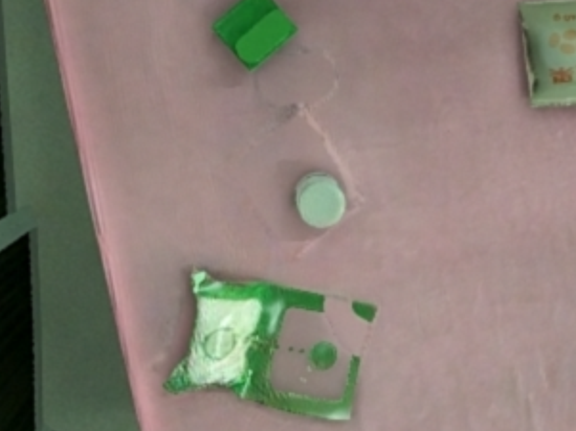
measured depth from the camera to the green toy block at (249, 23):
0.686 metres
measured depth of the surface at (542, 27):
0.719 metres
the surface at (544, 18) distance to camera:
0.719 metres
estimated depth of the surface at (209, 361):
0.761 metres
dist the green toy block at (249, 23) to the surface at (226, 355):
0.352 metres
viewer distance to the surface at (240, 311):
0.765 metres
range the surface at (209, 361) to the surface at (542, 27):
0.510 metres
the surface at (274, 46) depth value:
0.692 metres
